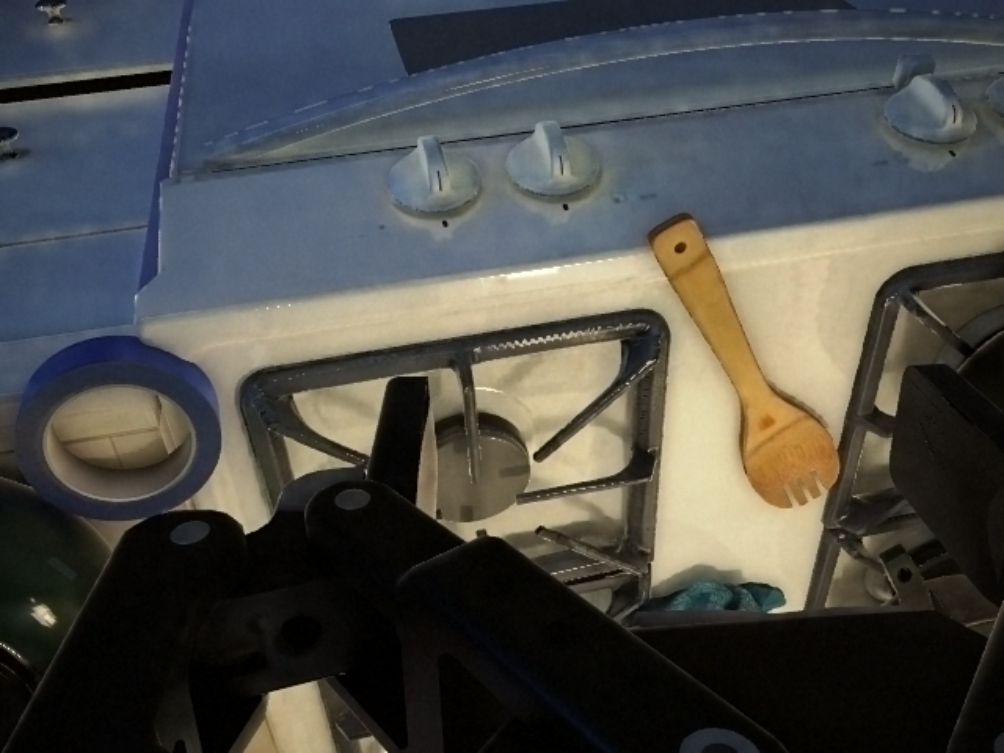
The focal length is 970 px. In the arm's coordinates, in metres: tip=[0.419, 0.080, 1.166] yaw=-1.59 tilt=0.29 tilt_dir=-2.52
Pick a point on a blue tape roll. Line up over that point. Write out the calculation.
Blue tape roll: pixel (193, 463)
Spot straight below the gripper: above the picture
Error right in the picture ≈ -0.148 m
Error up in the picture ≈ -0.263 m
Picture right, in the arm's axes = (cos(yaw), sin(yaw)) = (cos(-1.59), sin(-1.59)) = (-0.019, -1.000)
Picture up, in the arm's axes = (-sin(yaw), cos(yaw)) = (1.000, -0.019)
Move = error right × picture right + error up × picture up = -0.148 × (-0.019, -1.000) + (-0.263) × (1.000, -0.019) = (-0.260, 0.153) m
New position = tip + move = (0.419, 0.080) + (-0.260, 0.153) = (0.159, 0.233) m
Distance to move = √((-0.260)² + 0.153²) = 0.302 m
Already lined up (within 0.02 m)? 0.302 ≥ 0.02, so no
